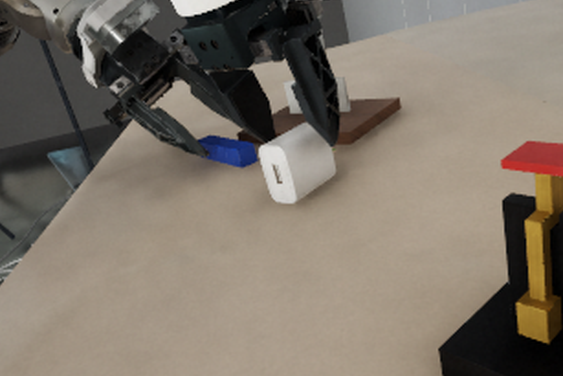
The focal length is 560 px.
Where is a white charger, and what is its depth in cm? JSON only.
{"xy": [287, 165], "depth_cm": 34.6}
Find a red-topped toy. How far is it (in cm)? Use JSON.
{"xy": [556, 193], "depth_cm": 16.0}
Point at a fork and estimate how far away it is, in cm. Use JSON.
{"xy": [233, 151], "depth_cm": 44.5}
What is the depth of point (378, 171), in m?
0.38
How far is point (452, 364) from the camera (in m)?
0.18
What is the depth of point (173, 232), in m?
0.36
